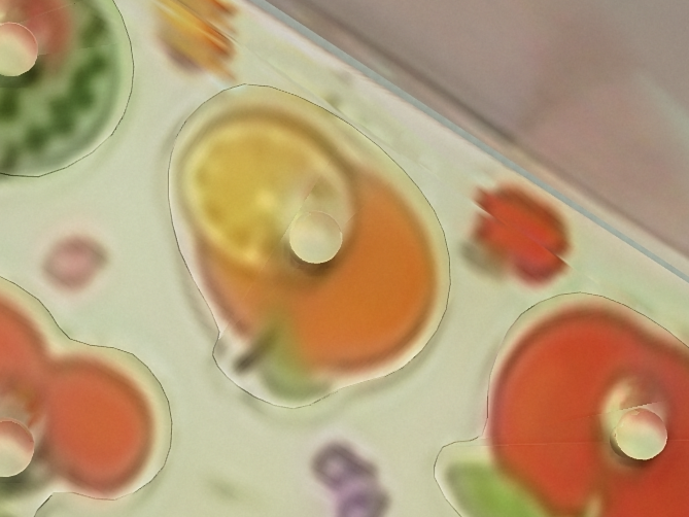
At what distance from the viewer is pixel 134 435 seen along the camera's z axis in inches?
11.66

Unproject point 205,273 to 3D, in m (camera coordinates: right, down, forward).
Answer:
(-0.027, 0.003, 0.312)

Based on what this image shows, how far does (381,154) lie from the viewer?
335mm

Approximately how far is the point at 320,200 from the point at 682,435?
92 millimetres

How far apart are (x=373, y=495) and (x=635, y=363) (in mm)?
69

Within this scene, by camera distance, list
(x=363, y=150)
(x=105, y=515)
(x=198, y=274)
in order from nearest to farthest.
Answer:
(x=105, y=515)
(x=198, y=274)
(x=363, y=150)

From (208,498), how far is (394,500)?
38 millimetres

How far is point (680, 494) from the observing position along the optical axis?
333 mm

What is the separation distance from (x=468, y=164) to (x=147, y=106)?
71 mm

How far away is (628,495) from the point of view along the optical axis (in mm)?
329

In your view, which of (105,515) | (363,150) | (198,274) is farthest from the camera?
(363,150)

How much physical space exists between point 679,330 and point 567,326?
27mm

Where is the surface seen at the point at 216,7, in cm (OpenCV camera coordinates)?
(-2.7, -5.3, 33.3)

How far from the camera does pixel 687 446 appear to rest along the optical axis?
1.107 feet

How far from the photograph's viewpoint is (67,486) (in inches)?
11.36

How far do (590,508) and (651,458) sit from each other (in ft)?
0.062

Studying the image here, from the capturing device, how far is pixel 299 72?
0.335 meters

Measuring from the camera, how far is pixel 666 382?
0.341m

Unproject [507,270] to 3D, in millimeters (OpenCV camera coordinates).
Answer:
(34, 3, 337)

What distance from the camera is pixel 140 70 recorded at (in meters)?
0.322

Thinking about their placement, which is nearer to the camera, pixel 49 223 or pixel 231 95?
pixel 49 223

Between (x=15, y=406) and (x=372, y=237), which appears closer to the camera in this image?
(x=15, y=406)
